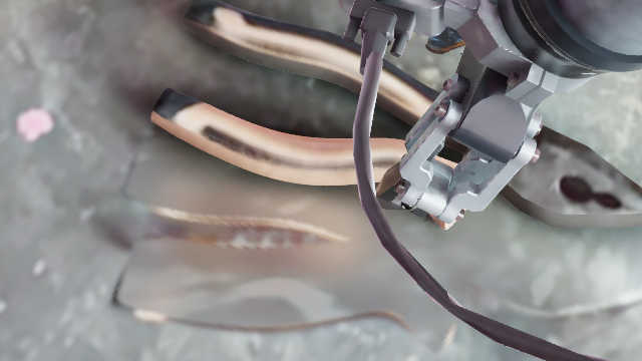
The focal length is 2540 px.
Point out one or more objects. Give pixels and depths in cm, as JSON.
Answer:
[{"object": "pliers", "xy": [221, 128], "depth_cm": 104.8}]

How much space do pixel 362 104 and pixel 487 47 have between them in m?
0.072

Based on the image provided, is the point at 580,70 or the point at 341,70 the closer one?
the point at 580,70

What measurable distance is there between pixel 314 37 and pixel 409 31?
0.156m

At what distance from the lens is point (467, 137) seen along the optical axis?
933mm

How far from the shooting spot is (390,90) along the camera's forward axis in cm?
105.4

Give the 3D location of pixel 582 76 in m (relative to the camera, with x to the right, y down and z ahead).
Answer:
(0.093, -0.037, 0.903)

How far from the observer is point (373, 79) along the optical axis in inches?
34.50

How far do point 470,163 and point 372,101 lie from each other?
116 mm

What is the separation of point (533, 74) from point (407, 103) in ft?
0.509

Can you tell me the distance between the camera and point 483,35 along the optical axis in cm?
90.5

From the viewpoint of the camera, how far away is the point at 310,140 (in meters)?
1.048

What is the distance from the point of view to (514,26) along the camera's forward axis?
2.937ft

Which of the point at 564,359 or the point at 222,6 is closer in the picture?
the point at 564,359

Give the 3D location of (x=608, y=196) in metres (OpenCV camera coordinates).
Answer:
(0.118, 0.006, 1.043)

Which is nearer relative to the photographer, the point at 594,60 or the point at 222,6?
the point at 594,60

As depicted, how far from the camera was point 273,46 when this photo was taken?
106.3 centimetres

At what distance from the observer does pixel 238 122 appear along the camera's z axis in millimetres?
1050
